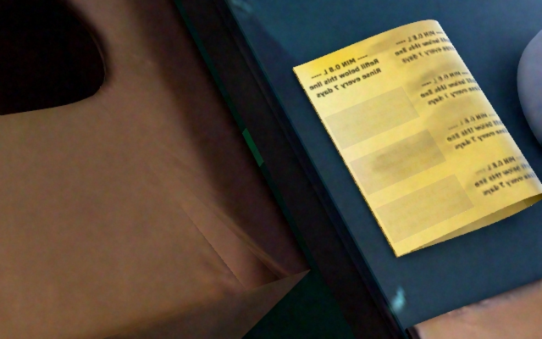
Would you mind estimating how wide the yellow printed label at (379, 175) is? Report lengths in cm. 2.6
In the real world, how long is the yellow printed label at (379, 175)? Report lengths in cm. 6.0
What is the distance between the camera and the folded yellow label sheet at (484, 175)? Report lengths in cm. 57.3
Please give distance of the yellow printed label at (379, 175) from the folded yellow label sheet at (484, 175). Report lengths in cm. 7.1
